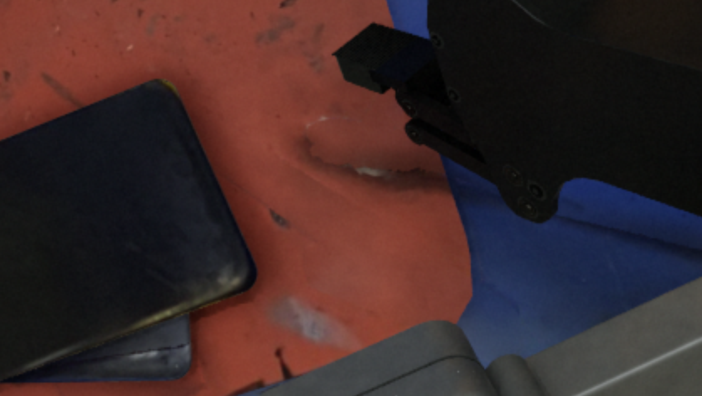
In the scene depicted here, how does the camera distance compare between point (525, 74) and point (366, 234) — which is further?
point (366, 234)

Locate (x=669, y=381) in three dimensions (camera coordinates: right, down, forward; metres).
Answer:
(0.052, 0.030, 0.237)

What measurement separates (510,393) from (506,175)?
0.137 m

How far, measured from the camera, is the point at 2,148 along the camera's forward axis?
0.494 m

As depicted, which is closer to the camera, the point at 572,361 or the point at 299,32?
the point at 572,361

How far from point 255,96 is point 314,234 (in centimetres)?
5.3

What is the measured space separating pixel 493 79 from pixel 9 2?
230 millimetres

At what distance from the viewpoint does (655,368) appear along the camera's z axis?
0.768ft

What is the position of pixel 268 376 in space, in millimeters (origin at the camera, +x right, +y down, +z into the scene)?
(-29, 64, 513)

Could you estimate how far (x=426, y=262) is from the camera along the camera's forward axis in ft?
1.670

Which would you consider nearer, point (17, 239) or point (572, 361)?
point (572, 361)

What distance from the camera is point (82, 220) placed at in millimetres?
496

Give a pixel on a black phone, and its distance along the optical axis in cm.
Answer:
(51, 265), 49.7 cm

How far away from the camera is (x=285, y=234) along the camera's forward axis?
0.510m

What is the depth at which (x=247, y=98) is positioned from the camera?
506 mm

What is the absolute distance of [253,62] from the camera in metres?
0.506

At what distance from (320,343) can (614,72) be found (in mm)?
229

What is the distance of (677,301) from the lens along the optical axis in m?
0.242
